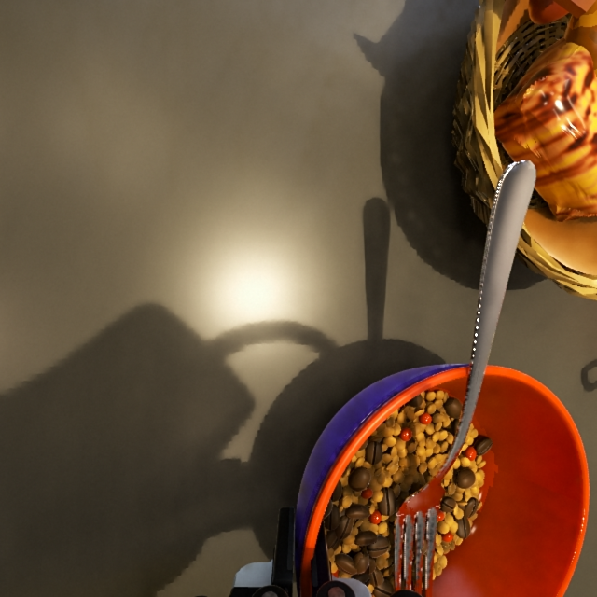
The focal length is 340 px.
depth of the silver utensil at 506,230 around 120 mm
If you stretched a string from the silver utensil at 506,230 straight to the spot at 370,122, how long would it be? around 102 mm
Camera distance of the spot at 62,296? around 147 mm
